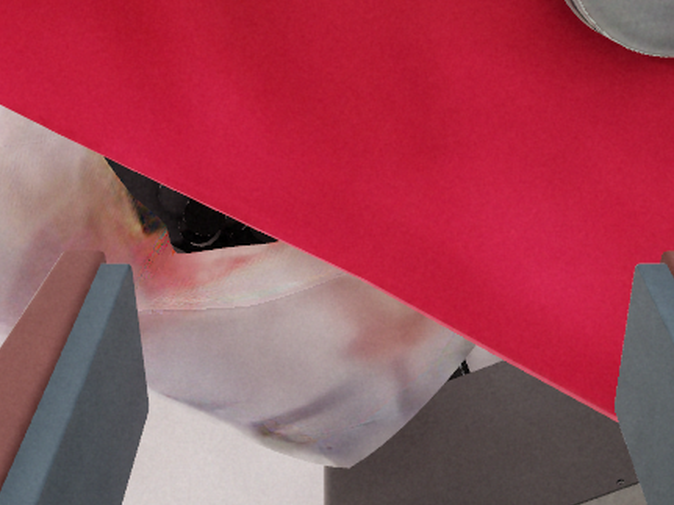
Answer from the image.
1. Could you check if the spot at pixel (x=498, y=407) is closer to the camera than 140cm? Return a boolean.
true
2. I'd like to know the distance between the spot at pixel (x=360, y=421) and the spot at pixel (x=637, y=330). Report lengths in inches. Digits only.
22.0
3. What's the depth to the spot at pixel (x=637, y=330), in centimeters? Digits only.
10.2
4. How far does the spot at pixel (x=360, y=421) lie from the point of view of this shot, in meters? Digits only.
0.651
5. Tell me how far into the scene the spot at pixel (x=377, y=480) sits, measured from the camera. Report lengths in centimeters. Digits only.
69.5
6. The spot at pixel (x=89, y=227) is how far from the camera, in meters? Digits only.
0.600
